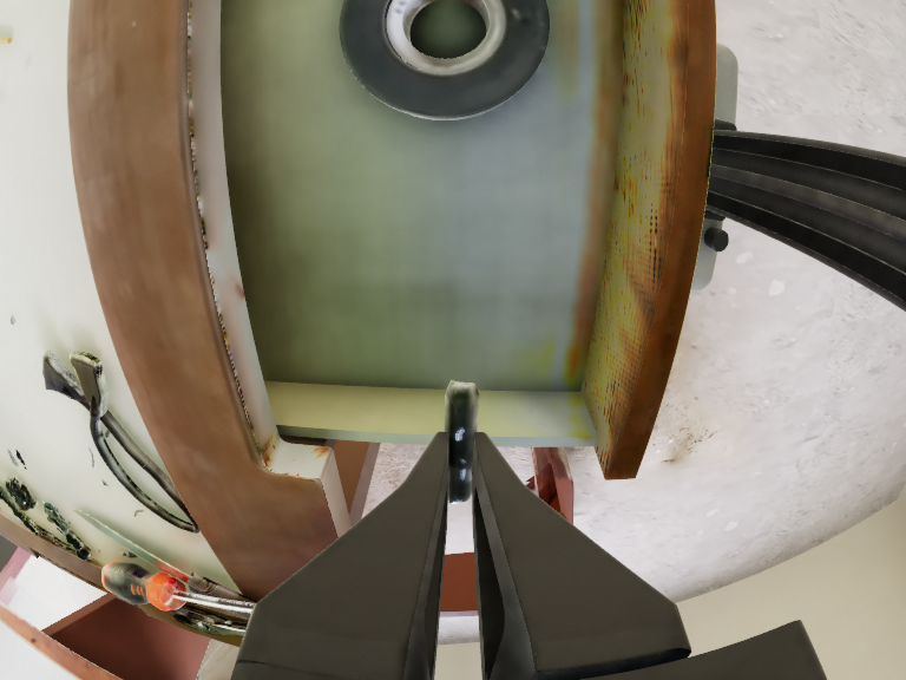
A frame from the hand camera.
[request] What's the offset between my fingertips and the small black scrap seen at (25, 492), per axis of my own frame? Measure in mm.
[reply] Approximately 389 millimeters left, 144 millimeters down and 40 millimeters forward.
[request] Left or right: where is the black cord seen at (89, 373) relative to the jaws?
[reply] Going by the photo, left.
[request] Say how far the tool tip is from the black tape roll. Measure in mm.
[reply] My estimate: 122 millimeters.
